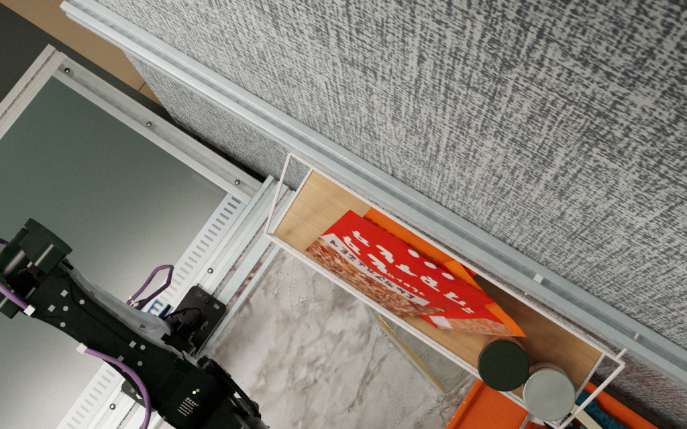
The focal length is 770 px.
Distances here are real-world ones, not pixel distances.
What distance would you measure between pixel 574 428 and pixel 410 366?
0.260m

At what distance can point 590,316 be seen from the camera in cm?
81.9

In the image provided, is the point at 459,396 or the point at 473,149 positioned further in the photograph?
the point at 459,396

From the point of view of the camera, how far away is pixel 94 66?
2206 mm

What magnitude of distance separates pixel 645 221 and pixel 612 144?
107mm

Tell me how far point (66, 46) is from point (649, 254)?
1.975 metres

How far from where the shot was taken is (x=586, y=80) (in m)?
0.450

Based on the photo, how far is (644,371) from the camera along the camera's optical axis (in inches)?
39.71

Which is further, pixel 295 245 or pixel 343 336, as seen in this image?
pixel 343 336

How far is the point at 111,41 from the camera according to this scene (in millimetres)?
952

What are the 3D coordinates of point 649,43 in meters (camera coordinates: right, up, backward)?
(0.152, 0.085, -0.384)

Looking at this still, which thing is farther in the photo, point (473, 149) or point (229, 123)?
point (229, 123)

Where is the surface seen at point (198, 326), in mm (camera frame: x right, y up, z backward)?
(-230, -178, -1230)

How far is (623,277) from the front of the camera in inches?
28.48

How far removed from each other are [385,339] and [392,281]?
0.919 ft

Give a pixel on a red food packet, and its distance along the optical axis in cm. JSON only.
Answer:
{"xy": [375, 261], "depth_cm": 95.7}

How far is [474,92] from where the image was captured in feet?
1.810

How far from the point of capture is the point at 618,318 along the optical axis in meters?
0.816
